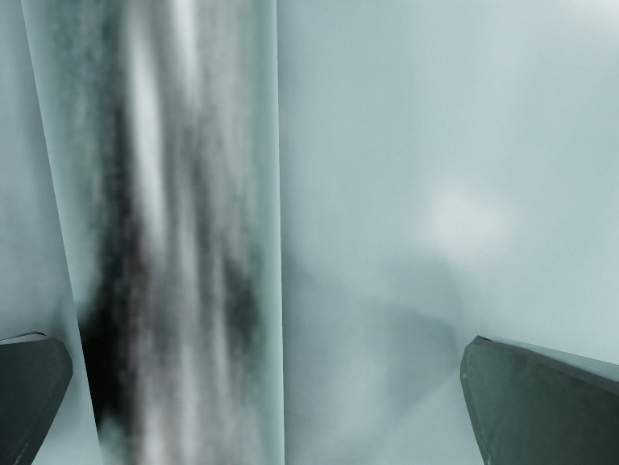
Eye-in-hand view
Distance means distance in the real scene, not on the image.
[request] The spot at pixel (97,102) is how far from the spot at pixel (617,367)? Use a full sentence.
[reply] The spot at pixel (97,102) lies at a distance from the spot at pixel (617,367) of about 6.9 cm.
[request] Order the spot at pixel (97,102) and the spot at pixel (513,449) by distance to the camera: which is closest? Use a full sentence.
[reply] Out of the spot at pixel (97,102) and the spot at pixel (513,449), closest to the camera is the spot at pixel (97,102).
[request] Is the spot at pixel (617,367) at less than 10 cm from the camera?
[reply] Yes
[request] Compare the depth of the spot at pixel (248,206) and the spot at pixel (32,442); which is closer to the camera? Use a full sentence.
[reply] Of the two, the spot at pixel (248,206) and the spot at pixel (32,442), the one nearest the camera is the spot at pixel (248,206).
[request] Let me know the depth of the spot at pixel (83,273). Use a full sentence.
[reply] The range from the camera to the spot at pixel (83,273) is 6.1 cm.
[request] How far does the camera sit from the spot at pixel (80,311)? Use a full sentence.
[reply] Relative to the camera, the spot at pixel (80,311) sits at a depth of 6.5 cm.
